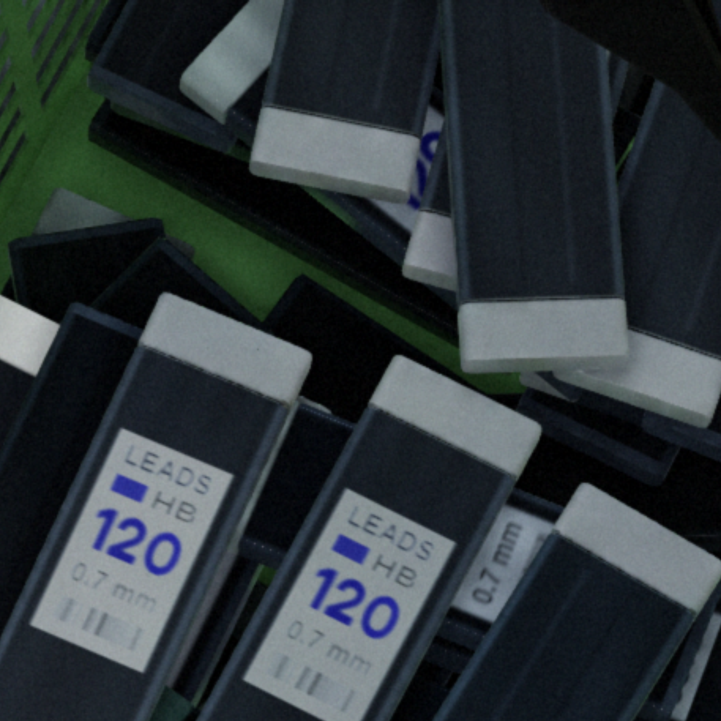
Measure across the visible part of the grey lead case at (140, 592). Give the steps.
True size ≈ 3.2 cm
Edges: (42, 547), (195, 617)
Size in pixels = √((195 - 42)² + (617 - 547)²) = 168 px
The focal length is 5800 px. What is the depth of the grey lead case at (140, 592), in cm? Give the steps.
Depth = focal length × true size / size in pixels = 5800 × 3.2 / 168 = 110.5 cm
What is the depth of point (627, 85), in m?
1.188
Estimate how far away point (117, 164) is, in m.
1.199
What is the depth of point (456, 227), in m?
1.121
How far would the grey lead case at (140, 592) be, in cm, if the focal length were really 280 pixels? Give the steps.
Depth = focal length × true size / size in pixels = 280 × 3.2 / 168 = 5.3 cm
